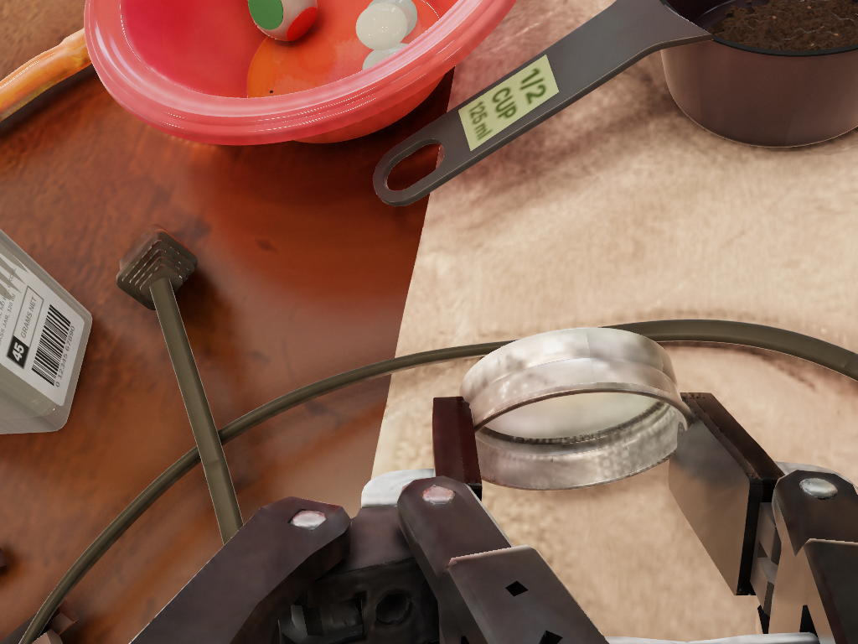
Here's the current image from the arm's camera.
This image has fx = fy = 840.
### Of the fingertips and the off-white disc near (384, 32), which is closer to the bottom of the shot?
The fingertips.

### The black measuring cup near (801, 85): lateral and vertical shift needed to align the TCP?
6.8cm right / 6.7cm up.

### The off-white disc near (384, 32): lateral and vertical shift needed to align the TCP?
3.9cm left / 8.1cm up.

